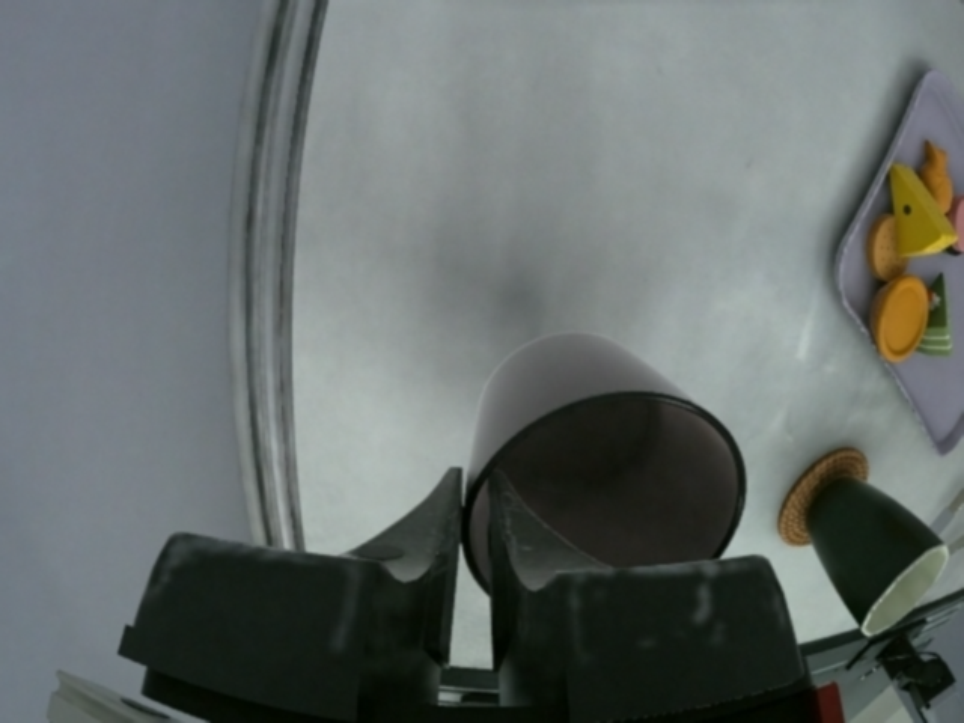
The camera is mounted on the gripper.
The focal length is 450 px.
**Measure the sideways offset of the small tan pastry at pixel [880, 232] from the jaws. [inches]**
10.3 inches to the right

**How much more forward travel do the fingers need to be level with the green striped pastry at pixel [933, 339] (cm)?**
9.3 centimeters

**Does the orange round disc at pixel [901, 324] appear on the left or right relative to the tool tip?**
right

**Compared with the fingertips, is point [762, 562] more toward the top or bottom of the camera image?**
bottom

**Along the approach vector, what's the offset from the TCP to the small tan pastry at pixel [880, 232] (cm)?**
13.1 centimeters

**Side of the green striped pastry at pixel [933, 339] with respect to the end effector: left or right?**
right

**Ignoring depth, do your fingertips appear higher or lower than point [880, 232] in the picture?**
lower

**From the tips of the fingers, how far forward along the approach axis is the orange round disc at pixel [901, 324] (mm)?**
100 millimeters

